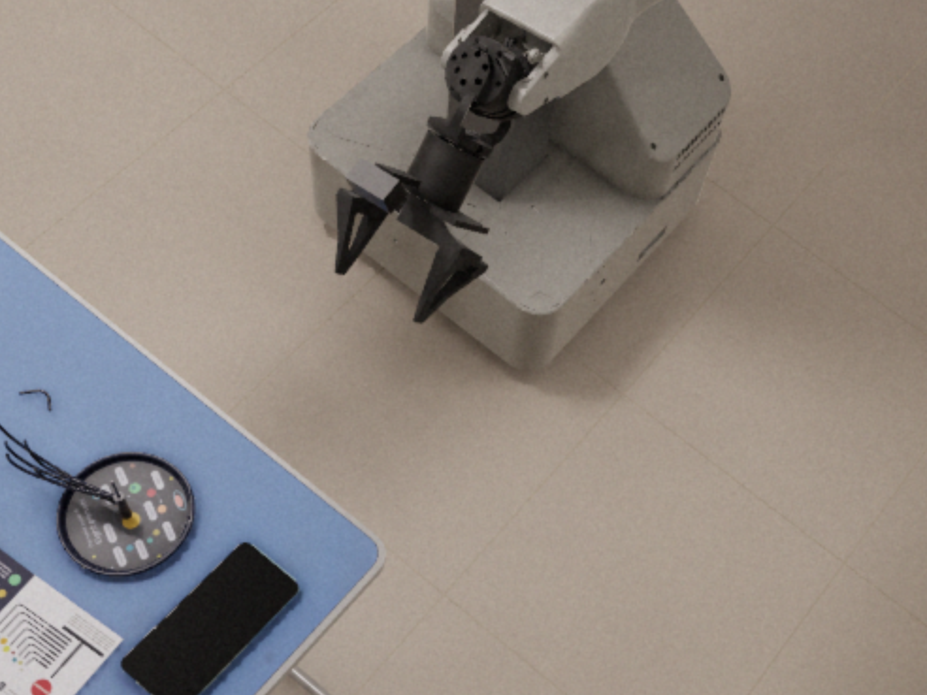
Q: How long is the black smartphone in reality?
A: 0.16 metres, roughly.
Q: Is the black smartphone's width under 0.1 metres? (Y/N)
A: Y
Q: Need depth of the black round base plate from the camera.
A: Roughly 1.34 metres.
